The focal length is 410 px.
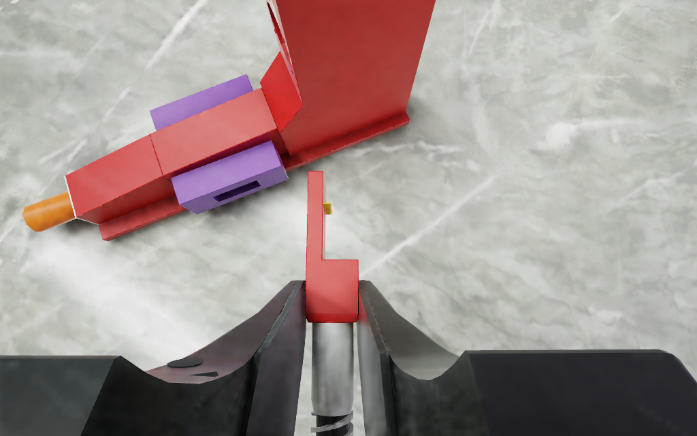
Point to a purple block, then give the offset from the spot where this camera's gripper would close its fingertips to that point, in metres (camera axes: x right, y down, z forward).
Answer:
(210, 192), offset (-0.063, -0.032, 0.060)

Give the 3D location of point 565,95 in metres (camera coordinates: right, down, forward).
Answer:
(0.130, -0.073, 0.244)

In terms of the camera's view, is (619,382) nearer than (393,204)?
Yes

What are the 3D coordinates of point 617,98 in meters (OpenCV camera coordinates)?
(0.160, -0.071, 0.243)

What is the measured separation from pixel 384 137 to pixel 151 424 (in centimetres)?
21.4

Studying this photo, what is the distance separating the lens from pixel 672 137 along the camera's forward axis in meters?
0.237

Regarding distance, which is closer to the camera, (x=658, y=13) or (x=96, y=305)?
(x=96, y=305)

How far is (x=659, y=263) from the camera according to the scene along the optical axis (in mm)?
223

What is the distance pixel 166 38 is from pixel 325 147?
126 mm

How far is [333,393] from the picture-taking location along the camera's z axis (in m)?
0.131

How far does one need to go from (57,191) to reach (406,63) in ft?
0.683

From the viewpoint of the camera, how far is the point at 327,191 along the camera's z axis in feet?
0.766

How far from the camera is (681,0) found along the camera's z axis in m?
0.256

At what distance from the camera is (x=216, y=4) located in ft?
0.853

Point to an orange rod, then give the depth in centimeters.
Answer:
(50,208), 21.0 centimeters

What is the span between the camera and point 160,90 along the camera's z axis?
0.248 m

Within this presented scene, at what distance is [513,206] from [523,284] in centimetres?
4.4

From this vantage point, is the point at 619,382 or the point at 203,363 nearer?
the point at 619,382

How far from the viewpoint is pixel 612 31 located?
0.252m
